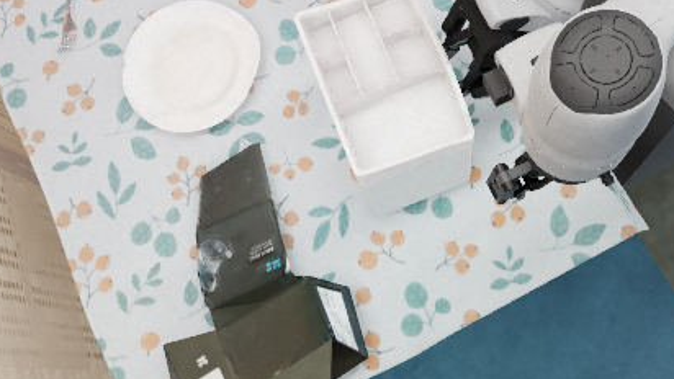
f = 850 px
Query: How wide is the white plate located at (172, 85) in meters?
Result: roughly 0.20 metres
